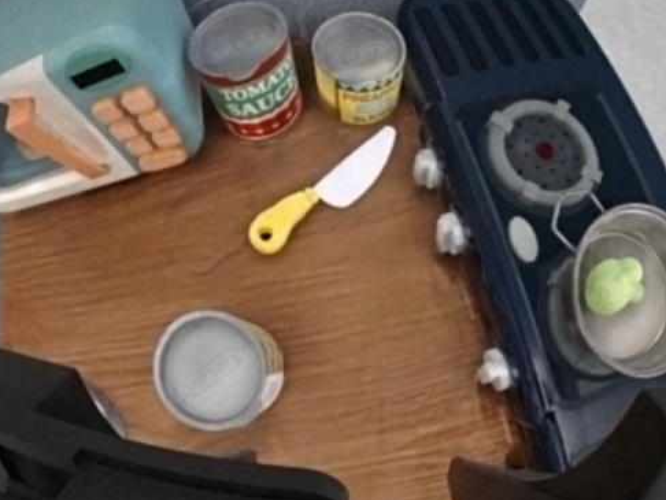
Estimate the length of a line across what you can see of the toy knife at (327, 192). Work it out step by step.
Actual size ≈ 12.1 cm
Edges: (253, 245), (391, 148)
Size in pixels = √((391 - 253)² + (245 - 148)²) = 169 px
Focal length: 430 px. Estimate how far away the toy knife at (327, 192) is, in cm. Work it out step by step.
Distance from the camera = focal length · actual size / size in pixels = 430 · 12.1 / 169 = 30.8 cm
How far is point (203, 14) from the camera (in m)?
0.302
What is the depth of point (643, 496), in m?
0.043
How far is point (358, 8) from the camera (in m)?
0.340
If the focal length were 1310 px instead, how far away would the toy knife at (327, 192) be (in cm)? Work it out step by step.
Distance from the camera = focal length · actual size / size in pixels = 1310 · 12.1 / 169 = 93.8 cm
